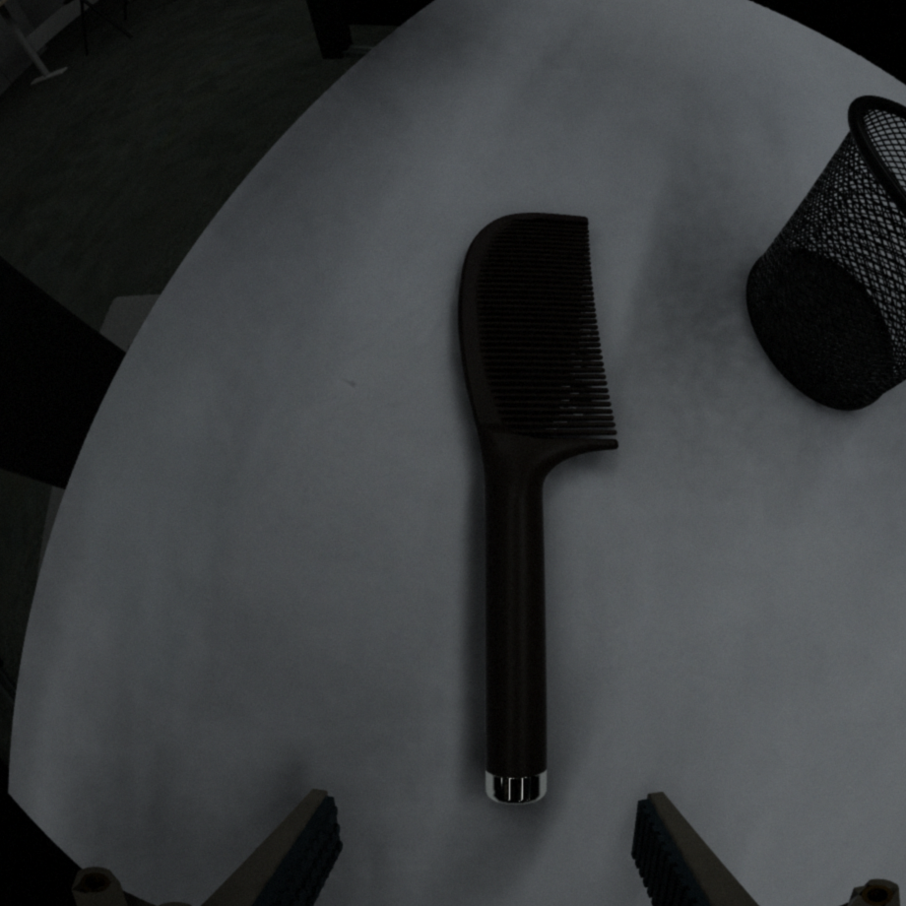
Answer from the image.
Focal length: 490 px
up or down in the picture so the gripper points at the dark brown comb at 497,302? Up
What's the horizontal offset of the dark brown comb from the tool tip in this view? Right 0.3 centimeters
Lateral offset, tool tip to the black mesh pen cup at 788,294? Right 13.2 centimeters
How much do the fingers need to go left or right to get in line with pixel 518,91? Right 1.4 centimeters
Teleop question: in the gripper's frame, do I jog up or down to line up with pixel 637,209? Up
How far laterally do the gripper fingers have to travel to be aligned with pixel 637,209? Right 6.6 centimeters
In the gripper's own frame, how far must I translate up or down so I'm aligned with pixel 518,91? Up 31.5 centimeters
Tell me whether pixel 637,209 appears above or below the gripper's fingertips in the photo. Above
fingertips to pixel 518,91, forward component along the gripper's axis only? Roughly 6.7 centimeters
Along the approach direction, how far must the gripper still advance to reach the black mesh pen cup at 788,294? Roughly 4.9 centimeters
